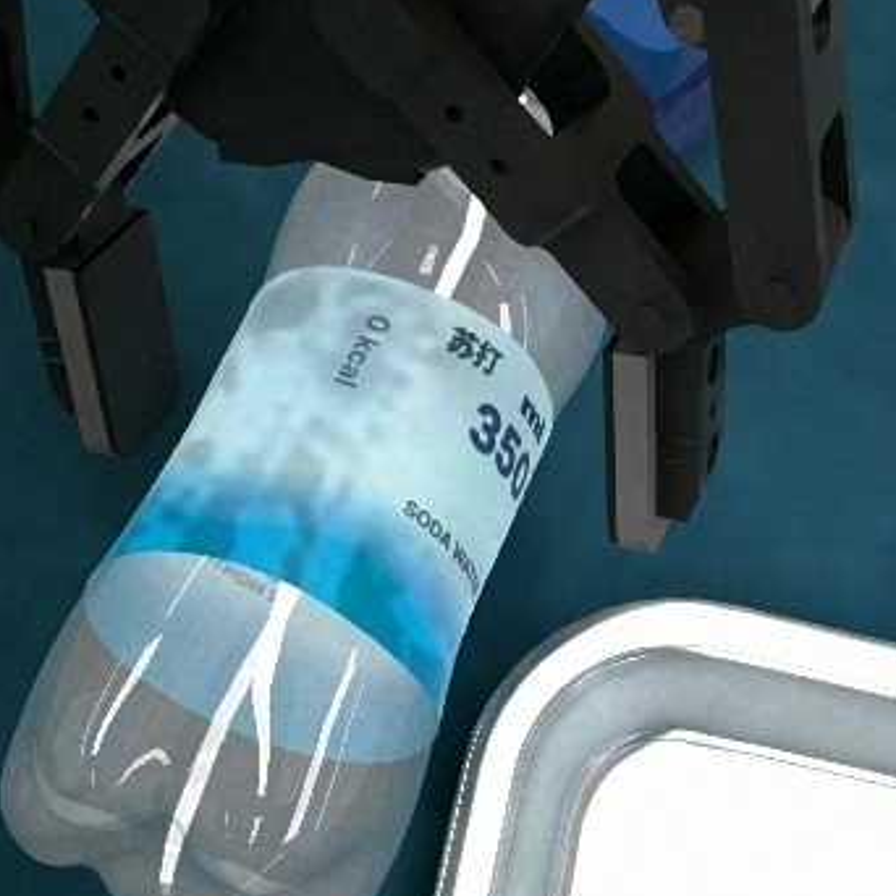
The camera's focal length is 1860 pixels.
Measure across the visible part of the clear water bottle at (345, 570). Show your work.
True size ≈ 5.3 cm
Edge pixels: (157, 476), (466, 631)
Size in pixels = √((466 − 157)² + (631 − 476)²) = 346 px
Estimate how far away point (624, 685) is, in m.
0.318
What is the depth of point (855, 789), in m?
0.329
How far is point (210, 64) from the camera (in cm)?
25.9
